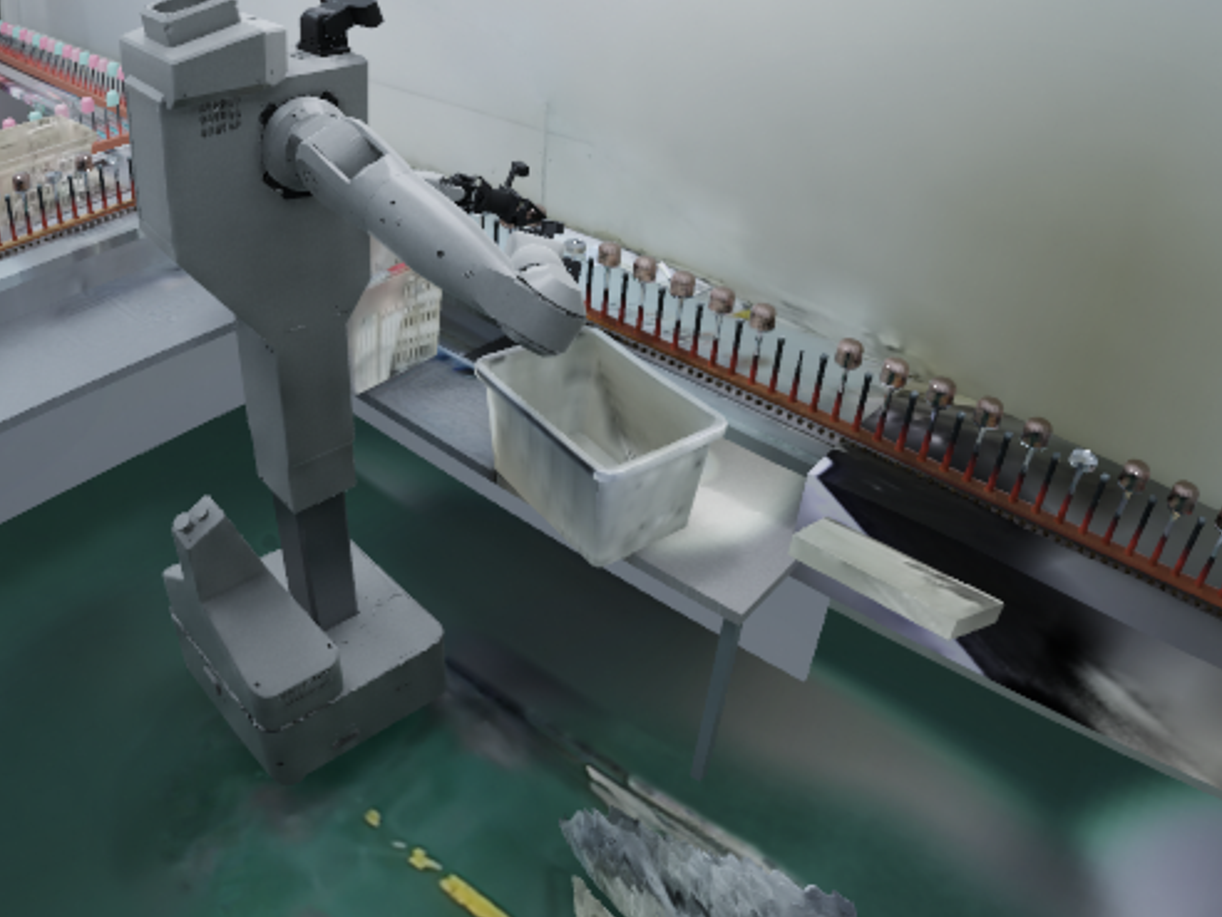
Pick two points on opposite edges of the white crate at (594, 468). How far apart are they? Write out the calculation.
Real span ~ 37.2 cm
Edges: (526, 499), (655, 370)
Apparent span = sqrt((655 - 526)**2 + (499 - 370)**2) = 182 px
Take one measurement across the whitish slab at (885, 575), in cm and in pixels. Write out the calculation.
Real span ~ 38.4 cm
Edges: (797, 531), (985, 626)
Apparent span = sqrt((985 - 797)**2 + (626 - 531)**2) = 211 px
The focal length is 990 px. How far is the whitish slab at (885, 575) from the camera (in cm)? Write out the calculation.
Depth = focal length * real span / apparent span = 990 * 38.4 / 211 = 180.2 cm
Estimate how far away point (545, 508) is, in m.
1.957
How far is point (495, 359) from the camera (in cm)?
199.8
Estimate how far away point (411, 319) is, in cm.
233.2
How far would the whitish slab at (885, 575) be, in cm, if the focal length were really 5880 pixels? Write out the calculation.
Depth = focal length * real span / apparent span = 5880 * 38.4 / 211 = 1070.1 cm
